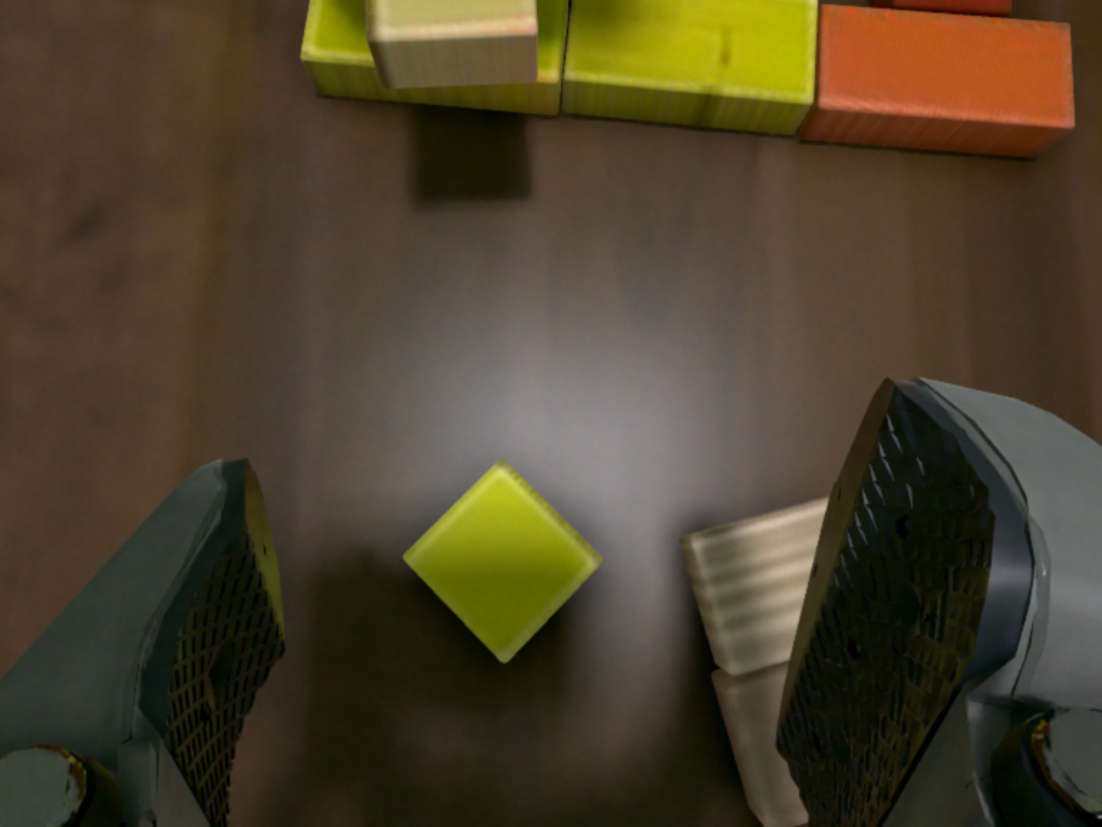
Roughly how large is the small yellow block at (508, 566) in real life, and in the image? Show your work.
True span ≈ 3.1 cm
Opposite edges: (450, 508), (555, 612)
Apparent span = √((555 − 450)² + (612 − 508)²) = 148 px
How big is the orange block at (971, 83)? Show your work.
True span ≈ 6.1 cm
Opposite edges: (815, 71), (1073, 92)
Apparent span = √((1073 − 815)² + (92 − 71)²) = 259 px
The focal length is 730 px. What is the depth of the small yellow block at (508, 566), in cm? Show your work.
Distance from the camera = focal length × true span ÷ apparent span = 730 × 3.1 ÷ 148 = 15.3 cm
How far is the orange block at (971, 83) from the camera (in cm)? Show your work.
Distance from the camera = focal length × true span ÷ apparent span = 730 × 6.1 ÷ 259 = 17.2 cm
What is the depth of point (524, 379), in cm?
17.4
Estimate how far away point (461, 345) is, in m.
0.176
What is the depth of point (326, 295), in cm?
17.8
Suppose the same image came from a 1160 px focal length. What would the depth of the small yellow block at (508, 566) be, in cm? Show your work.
Distance from the camera = focal length × true span ÷ apparent span = 1160 × 3.1 ÷ 148 = 24.3 cm
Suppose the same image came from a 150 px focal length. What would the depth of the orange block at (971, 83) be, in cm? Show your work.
Distance from the camera = focal length × true span ÷ apparent span = 150 × 6.1 ÷ 259 = 3.5 cm
